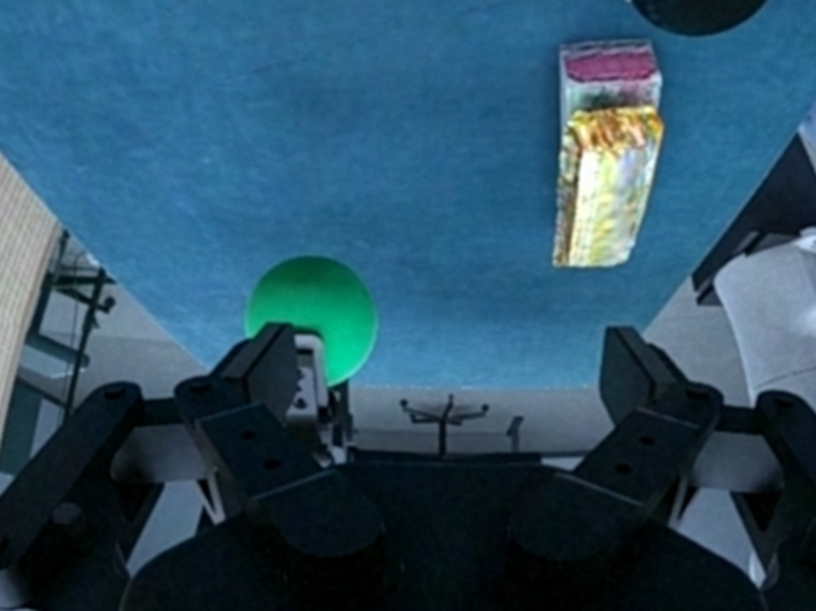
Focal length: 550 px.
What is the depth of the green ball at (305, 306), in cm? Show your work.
Physical size ≈ 6.0 cm
Edges: (259, 280), (372, 345)
Size in the image = √((372 − 259)² + (345 − 280)²) = 130 px
Depth = focal length × physical size ÷ size in the image = 550 × 6.0 ÷ 130 = 25.4 cm
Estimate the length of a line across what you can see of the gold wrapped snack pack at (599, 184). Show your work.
Physical size ≈ 6.3 cm
Edges: (558, 178), (648, 193)
Size in the image = √((648 − 558)² + (193 − 178)²) = 91 px
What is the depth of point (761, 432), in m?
0.09
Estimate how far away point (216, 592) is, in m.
0.05
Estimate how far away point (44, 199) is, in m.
0.47
